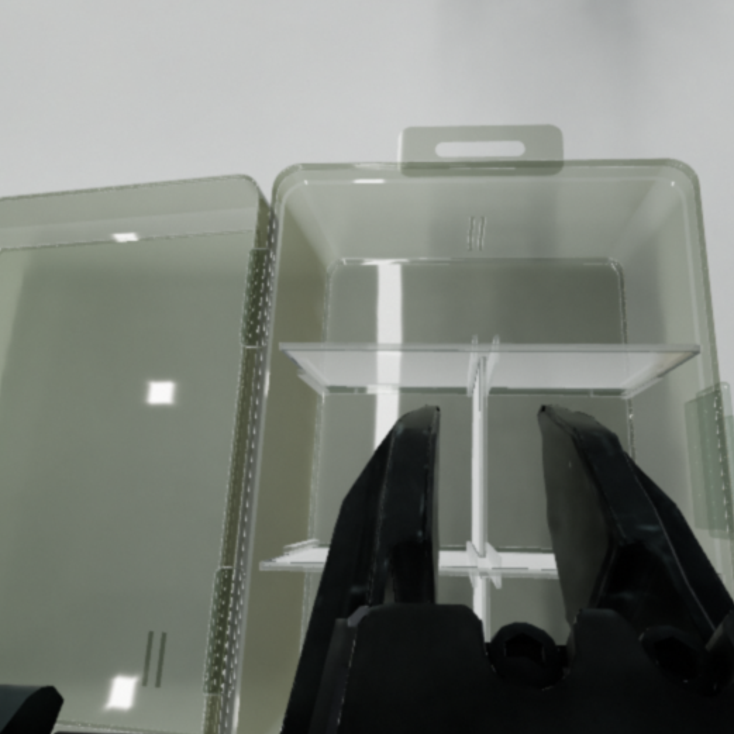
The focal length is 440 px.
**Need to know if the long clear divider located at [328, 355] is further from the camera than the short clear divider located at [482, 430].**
Yes.

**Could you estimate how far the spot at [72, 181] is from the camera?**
8.3 inches.

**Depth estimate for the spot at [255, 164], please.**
7.7 inches.

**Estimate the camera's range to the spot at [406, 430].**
3.1 inches.

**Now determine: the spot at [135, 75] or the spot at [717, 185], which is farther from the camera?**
The spot at [135, 75].

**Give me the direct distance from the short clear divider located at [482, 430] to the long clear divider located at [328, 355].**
1.9 inches.

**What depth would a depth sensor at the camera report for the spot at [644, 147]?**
6.6 inches.

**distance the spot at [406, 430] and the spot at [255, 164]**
6.2 inches.

